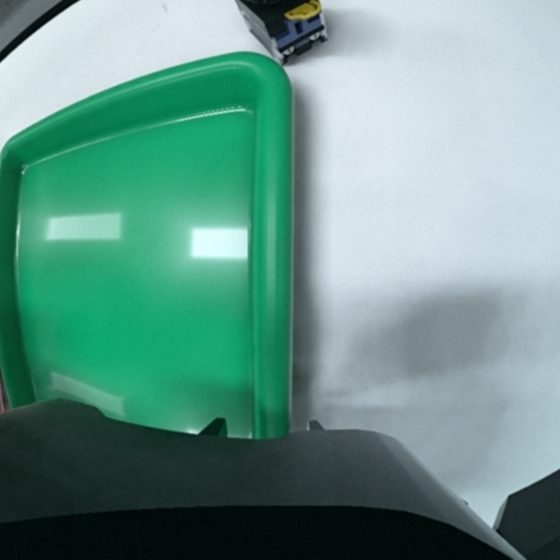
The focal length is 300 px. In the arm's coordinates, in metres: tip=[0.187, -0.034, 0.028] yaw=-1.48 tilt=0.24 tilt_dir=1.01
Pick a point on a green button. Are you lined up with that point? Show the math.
Green button: pixel (264, 2)
Going straight down, the gripper lands at: (276, 408)
Error right in the image ≈ 0.003 m
Error up in the image ≈ 0.187 m
Image right, in the arm's axes = (cos(yaw), sin(yaw)) = (cos(-1.48), sin(-1.48)) = (0.091, -0.996)
Image up, in the arm's axes = (-sin(yaw), cos(yaw)) = (0.996, 0.091)
Move = error right × image right + error up × image up = 0.003 × (0.091, -0.996) + 0.187 × (0.996, 0.091) = (0.187, 0.014) m
Target = tip + move = (0.187, -0.034) + (0.187, 0.014) = (0.374, -0.020) m
Length of the move = √(0.187² + 0.014²) = 0.188 m
Lined up (within 0.02 m)? 0.188 ≥ 0.02, so no
